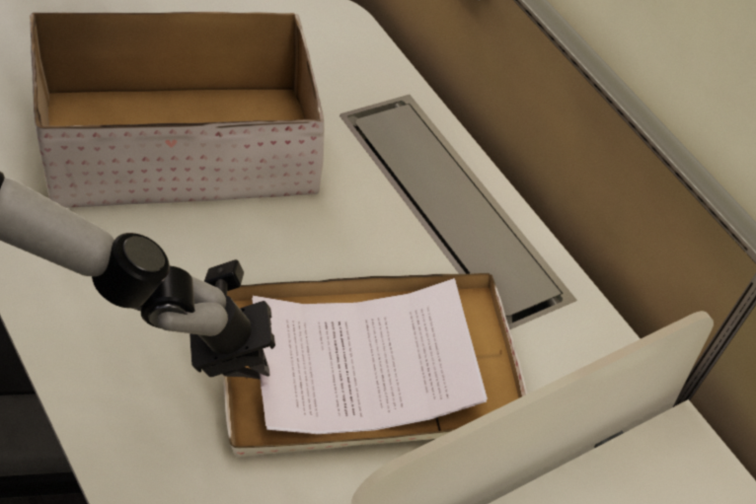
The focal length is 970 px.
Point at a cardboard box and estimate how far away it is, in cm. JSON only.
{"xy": [200, 135], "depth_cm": 136.3}
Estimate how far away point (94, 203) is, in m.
1.415
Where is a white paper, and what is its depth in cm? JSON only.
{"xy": [345, 344], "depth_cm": 135.0}
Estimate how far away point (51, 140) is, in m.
1.309
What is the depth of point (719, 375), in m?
1.390
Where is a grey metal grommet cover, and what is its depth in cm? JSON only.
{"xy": [489, 251], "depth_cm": 151.4}
